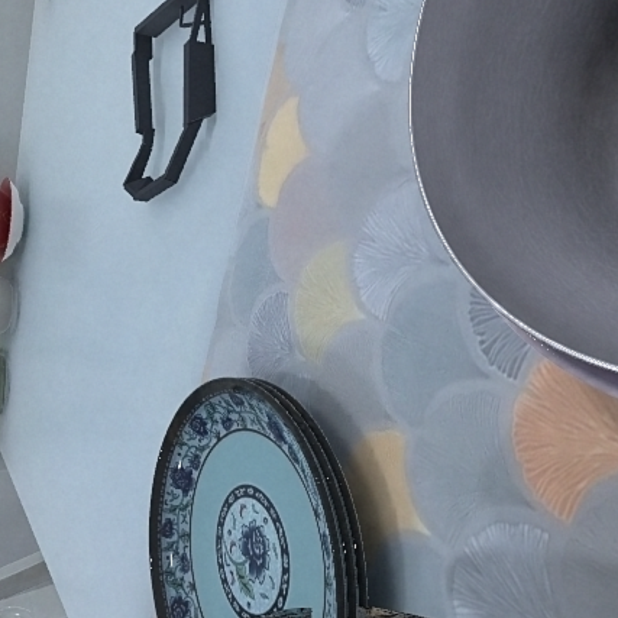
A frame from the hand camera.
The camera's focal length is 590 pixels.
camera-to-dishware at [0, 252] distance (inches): 34
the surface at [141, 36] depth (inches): 19
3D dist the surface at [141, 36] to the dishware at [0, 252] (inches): 20
